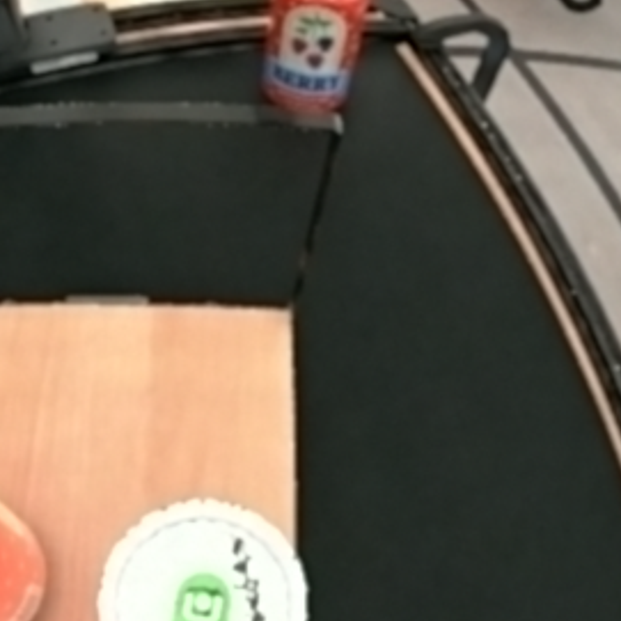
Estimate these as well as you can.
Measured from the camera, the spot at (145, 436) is 30.0 cm away.
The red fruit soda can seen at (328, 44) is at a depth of 43.7 cm.
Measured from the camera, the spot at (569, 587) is 34.1 cm away.
